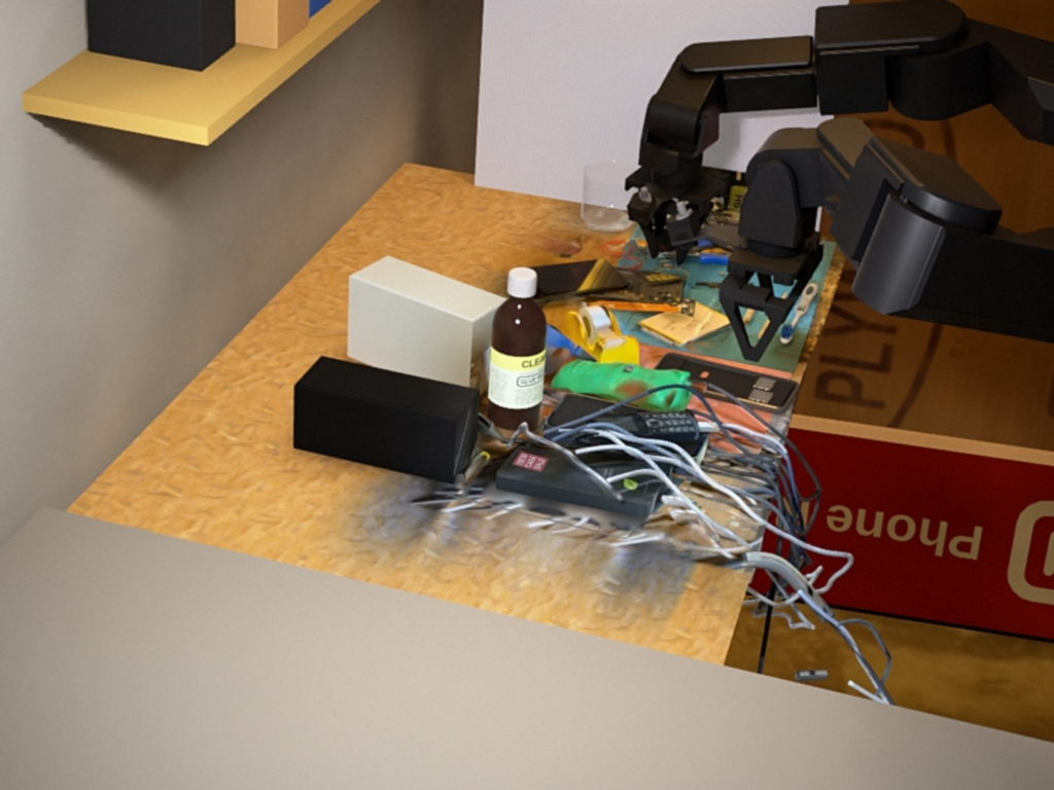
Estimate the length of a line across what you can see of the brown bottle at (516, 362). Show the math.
Real span ≈ 5.5 cm
Edges: (490, 361), (544, 364)
Apparent span = √((544 − 490)² + (364 − 361)²) = 54 px
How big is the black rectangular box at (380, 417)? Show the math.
Real span ≈ 18.6 cm
Edges: (293, 398), (477, 439)
Apparent span = √((477 − 293)² + (439 − 398)²) = 189 px
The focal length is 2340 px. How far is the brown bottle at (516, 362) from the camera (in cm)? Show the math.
Distance = focal length × real span ÷ apparent span = 2340 × 5.5 ÷ 54 = 238.3 cm
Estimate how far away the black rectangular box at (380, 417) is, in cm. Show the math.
Distance = focal length × real span ÷ apparent span = 2340 × 18.6 ÷ 189 = 230.3 cm
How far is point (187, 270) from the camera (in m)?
2.369
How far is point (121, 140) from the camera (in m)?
2.161
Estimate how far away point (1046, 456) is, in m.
3.435
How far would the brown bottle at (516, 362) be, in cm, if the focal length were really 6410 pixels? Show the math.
Distance = focal length × real span ÷ apparent span = 6410 × 5.5 ÷ 54 = 652.9 cm
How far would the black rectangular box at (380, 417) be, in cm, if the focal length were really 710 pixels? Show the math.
Distance = focal length × real span ÷ apparent span = 710 × 18.6 ÷ 189 = 69.9 cm
